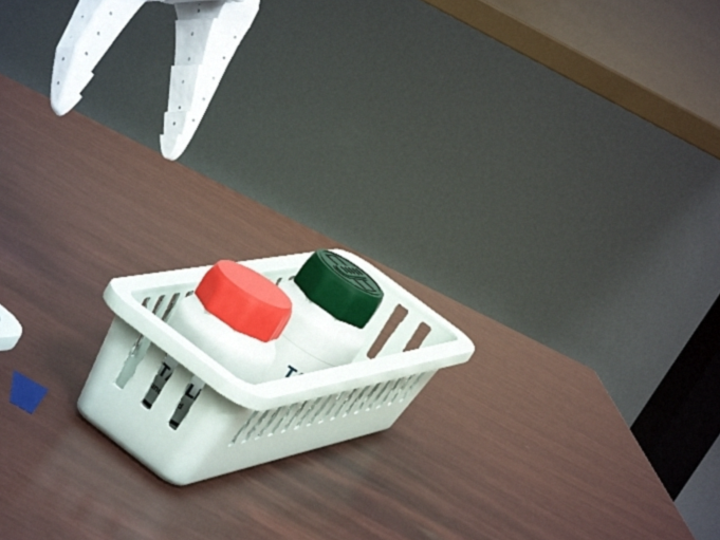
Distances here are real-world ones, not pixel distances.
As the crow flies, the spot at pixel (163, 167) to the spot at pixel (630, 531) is 0.31 m.
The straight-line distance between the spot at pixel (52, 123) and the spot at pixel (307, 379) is 0.38 m.
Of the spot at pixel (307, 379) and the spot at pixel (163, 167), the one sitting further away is the spot at pixel (163, 167).
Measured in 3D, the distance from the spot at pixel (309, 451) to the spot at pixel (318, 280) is 0.09 m.
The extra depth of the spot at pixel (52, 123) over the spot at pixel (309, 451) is 0.22 m.
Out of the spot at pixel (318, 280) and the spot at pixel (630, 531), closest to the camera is the spot at pixel (318, 280).
